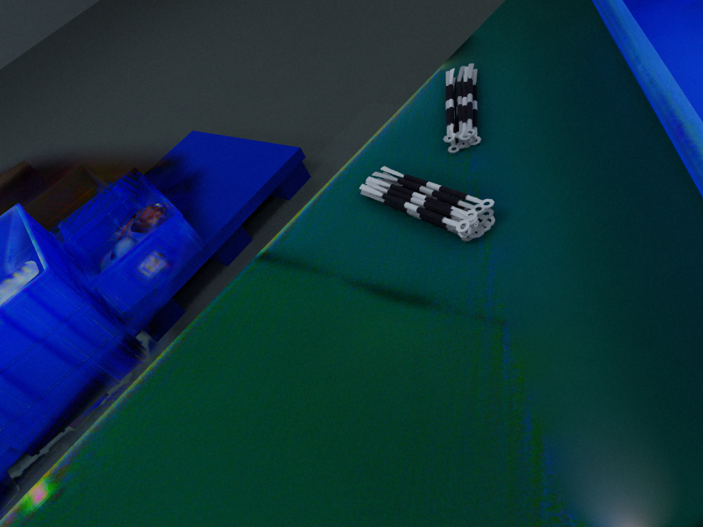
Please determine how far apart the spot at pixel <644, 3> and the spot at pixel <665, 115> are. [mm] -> 250 millimeters
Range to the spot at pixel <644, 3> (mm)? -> 415 millimeters
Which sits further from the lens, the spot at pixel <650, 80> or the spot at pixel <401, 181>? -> the spot at pixel <401, 181>
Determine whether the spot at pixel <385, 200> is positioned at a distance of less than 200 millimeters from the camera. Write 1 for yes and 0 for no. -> 0
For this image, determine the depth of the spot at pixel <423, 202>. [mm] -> 346 millimeters
